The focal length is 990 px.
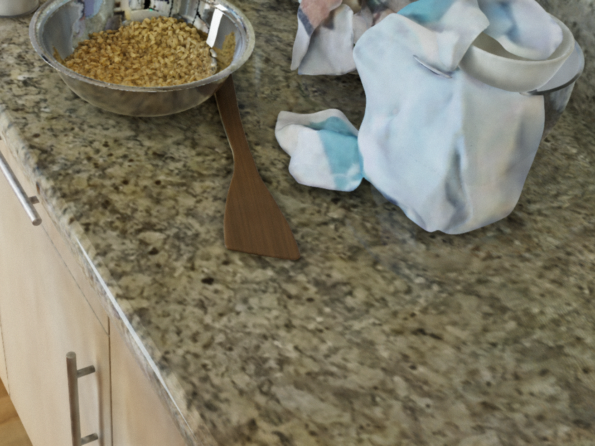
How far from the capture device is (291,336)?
0.843m

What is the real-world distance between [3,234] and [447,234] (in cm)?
66.7

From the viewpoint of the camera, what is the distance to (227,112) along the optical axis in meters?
1.076

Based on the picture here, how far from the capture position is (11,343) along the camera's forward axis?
1.523m

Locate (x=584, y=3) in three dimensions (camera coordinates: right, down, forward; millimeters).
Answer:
(323, -247, 1112)

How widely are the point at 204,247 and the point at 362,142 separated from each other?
19.4 cm

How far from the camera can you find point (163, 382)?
79.5cm

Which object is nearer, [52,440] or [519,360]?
[519,360]

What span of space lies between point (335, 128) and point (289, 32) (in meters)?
0.253

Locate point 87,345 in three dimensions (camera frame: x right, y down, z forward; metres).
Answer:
(-0.235, 0.138, 1.107)

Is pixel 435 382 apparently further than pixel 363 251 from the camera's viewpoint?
No

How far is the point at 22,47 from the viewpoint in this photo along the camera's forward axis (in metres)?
1.154

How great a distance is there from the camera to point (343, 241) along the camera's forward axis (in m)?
0.945

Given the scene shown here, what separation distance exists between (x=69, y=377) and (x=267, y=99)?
382 millimetres

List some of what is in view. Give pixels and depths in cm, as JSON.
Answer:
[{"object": "wooden spatula", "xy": [256, 210], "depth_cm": 95.4}]

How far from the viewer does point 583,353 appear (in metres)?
0.863

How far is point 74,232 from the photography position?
0.920 meters

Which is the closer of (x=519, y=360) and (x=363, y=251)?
(x=519, y=360)
